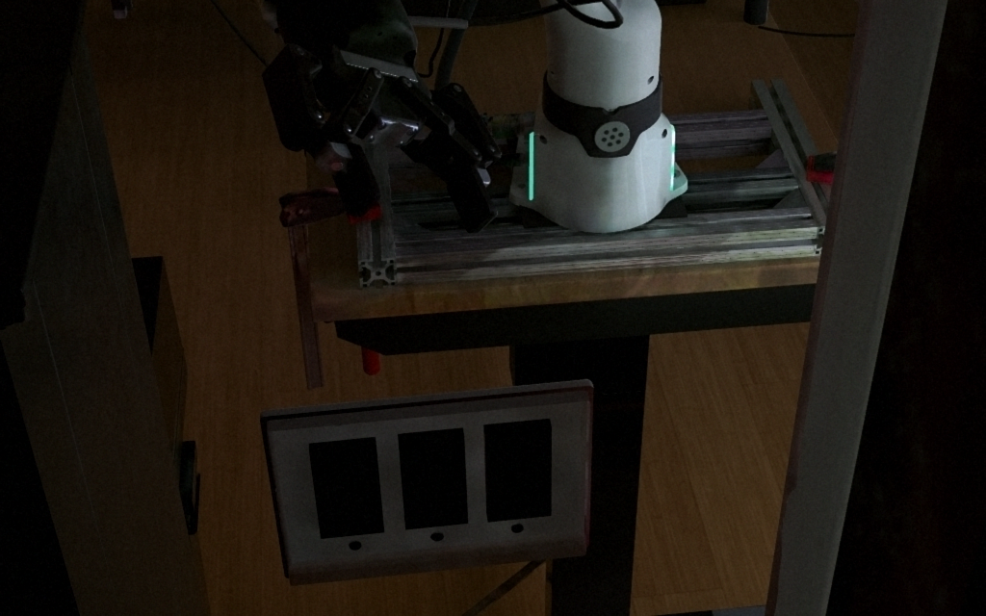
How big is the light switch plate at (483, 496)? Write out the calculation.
Actual span ≈ 17.2 cm
Edge pixels: (272, 498), (591, 468)
Span in pixels = √((591 − 272)² + (498 − 468)²) = 320 px
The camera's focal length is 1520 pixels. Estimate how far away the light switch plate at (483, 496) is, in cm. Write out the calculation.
Depth = focal length × actual span ÷ span in pixels = 1520 × 17.2 ÷ 320 = 81.7 cm
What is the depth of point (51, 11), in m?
0.949
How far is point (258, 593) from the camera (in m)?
2.257
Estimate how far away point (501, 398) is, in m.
0.774
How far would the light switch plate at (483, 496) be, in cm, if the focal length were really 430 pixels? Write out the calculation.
Depth = focal length × actual span ÷ span in pixels = 430 × 17.2 ÷ 320 = 23.1 cm
